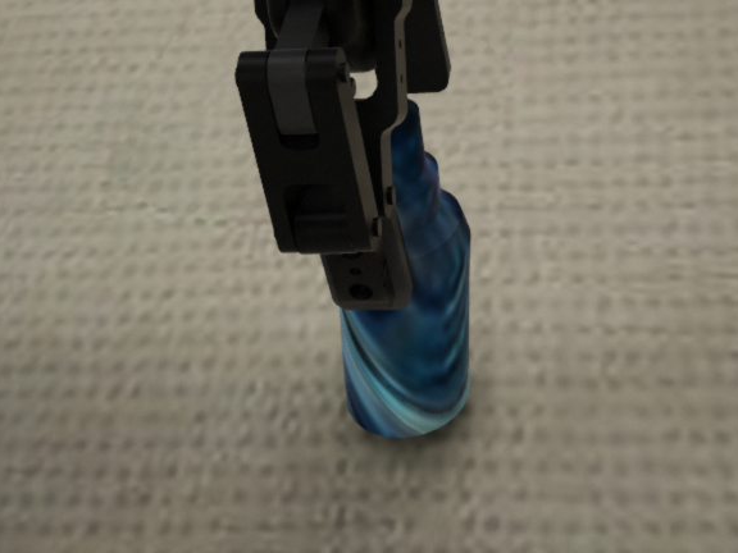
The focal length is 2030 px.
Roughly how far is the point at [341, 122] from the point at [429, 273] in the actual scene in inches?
4.7 inches
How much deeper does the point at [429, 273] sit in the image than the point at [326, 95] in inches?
4.6 inches
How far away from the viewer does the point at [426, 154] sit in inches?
23.3 inches
